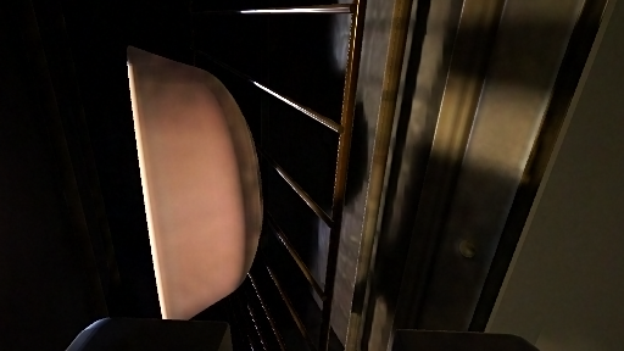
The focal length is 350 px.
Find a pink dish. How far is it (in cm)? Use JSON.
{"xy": [176, 145], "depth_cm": 10.4}
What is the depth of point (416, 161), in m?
0.177
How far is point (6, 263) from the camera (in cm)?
12.6
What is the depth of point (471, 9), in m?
0.128
